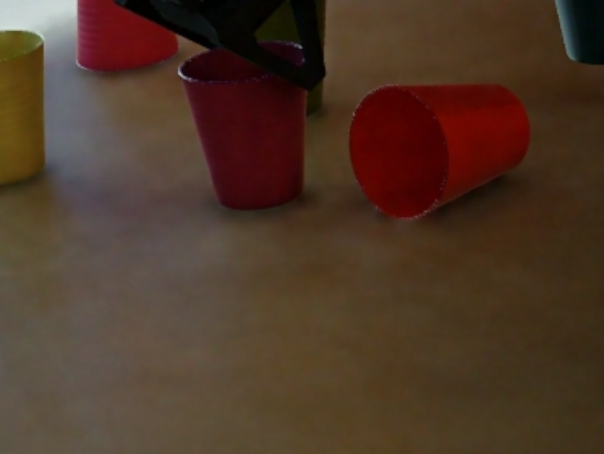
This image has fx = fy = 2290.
Compared to 0.16 feet, is the red-orange plastic cup at (x=408, y=133) wider? Yes
